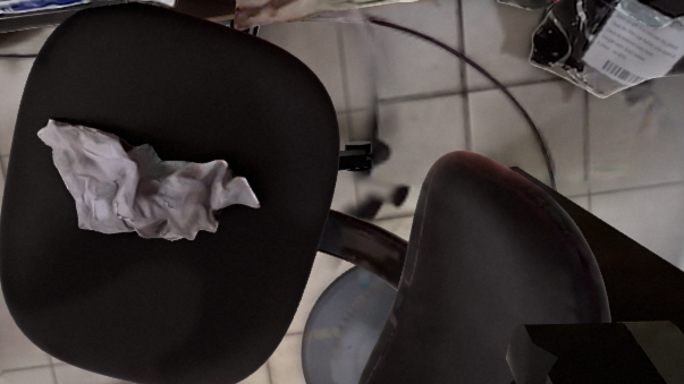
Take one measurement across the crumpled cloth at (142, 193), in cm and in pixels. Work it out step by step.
Real size ≈ 9.6 cm
Endpoints: (134, 230), (154, 149)
Size in the image = √((154 - 134)² + (230 - 149)²) = 83 px
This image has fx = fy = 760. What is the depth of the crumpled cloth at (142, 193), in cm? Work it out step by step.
Distance from the camera = focal length × real size / size in the image = 760 × 9.6 / 83 = 87.9 cm
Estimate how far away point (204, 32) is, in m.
0.848
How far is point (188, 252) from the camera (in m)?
0.911
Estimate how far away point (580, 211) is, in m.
1.061
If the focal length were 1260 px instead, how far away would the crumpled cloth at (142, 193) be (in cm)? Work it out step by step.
Distance from the camera = focal length × real size / size in the image = 1260 × 9.6 / 83 = 145.7 cm
